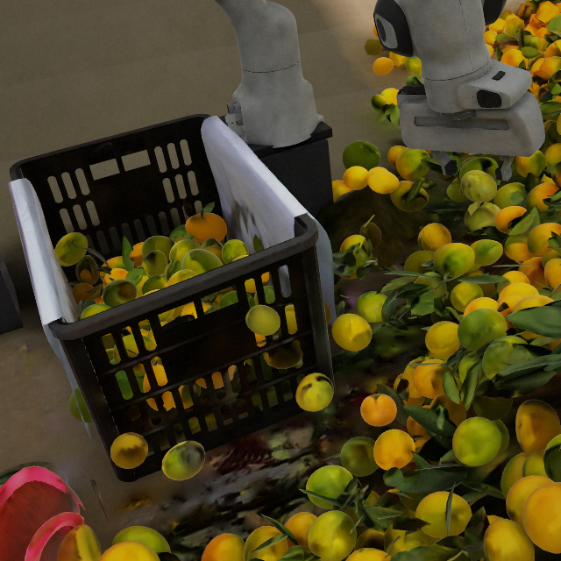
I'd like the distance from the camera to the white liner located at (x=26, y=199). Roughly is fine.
From where the picture was taken, the white liner located at (x=26, y=199) is about 4 feet away.

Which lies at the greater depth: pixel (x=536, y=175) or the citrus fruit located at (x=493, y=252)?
Checking pixel (x=536, y=175) against the citrus fruit located at (x=493, y=252), the farther from the camera turns out to be pixel (x=536, y=175).

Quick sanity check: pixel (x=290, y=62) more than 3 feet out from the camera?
Yes.

